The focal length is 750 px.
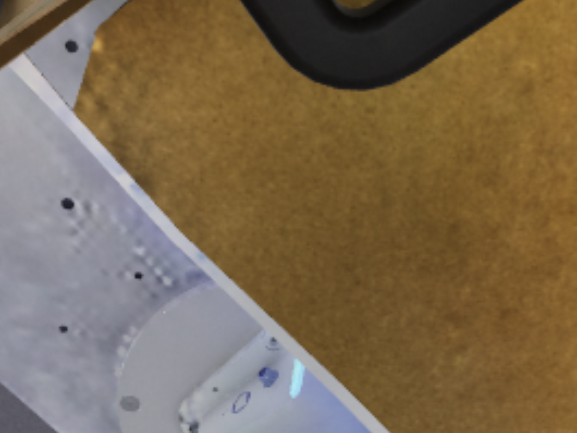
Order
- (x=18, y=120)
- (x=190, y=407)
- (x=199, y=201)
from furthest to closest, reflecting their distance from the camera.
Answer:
(x=190, y=407)
(x=18, y=120)
(x=199, y=201)

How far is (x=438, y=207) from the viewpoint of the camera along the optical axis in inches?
17.14

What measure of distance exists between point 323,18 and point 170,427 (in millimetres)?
598

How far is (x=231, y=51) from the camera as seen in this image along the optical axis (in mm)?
396

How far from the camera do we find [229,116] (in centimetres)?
41.2

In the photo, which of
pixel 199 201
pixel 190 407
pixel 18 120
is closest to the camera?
pixel 199 201

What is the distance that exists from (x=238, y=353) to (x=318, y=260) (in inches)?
11.21

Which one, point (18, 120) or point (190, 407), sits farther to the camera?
point (190, 407)

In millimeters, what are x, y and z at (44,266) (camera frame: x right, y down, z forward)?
(-220, 45, 687)

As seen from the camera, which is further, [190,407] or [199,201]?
[190,407]

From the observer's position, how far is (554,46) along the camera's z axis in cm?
39.3

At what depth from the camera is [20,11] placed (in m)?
0.18

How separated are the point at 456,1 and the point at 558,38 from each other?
0.18 m

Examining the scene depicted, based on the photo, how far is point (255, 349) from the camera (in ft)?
2.29

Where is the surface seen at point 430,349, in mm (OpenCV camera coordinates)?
(91, 85, 480)

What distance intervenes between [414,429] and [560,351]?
11.1cm

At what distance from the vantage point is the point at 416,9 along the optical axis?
233 millimetres

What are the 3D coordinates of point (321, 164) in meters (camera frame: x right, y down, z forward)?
(0.018, -0.029, 0.424)

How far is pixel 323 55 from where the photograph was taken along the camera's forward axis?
0.785 ft

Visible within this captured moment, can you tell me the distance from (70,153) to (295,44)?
0.44 m

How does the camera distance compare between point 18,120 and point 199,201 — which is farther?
point 18,120

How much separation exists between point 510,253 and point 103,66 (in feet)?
0.84

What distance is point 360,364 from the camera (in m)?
0.48
